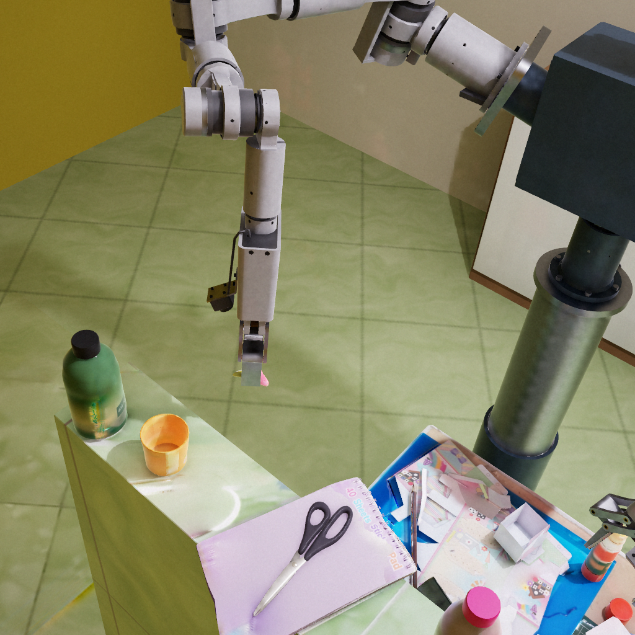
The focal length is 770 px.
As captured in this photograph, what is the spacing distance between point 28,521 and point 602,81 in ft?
6.416

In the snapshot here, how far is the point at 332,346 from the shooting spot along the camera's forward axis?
2843mm

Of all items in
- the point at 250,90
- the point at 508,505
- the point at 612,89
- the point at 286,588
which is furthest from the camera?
the point at 508,505

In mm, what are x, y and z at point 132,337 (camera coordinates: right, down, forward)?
(-673, 71, 2808)

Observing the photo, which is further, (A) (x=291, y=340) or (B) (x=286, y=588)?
(A) (x=291, y=340)

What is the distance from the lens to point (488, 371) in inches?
110.47

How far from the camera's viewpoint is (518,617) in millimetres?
1054

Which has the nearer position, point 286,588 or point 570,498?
point 286,588

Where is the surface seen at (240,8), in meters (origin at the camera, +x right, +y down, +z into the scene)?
(-0.097, -0.390, 0.975)

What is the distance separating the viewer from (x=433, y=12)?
3.798 feet

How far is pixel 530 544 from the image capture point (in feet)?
3.526

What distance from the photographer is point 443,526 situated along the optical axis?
113.9 cm

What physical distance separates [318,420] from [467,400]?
0.534 metres

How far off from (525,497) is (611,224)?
0.435 m

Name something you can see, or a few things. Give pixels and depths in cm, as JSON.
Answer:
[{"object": "printed paper sheet", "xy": [532, 577], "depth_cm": 109.8}, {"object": "orange cup", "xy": [161, 432], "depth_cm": 94.3}, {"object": "scissors", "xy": [322, 542], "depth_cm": 86.3}, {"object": "small open paper box", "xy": [526, 536], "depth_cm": 113.6}, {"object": "purple spiral notebook", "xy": [249, 562], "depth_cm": 84.8}, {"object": "green bottle", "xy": [85, 400], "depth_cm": 90.2}]

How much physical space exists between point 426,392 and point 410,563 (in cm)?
188.1

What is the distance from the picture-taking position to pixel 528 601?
107.2 cm

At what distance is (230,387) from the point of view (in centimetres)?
267.0
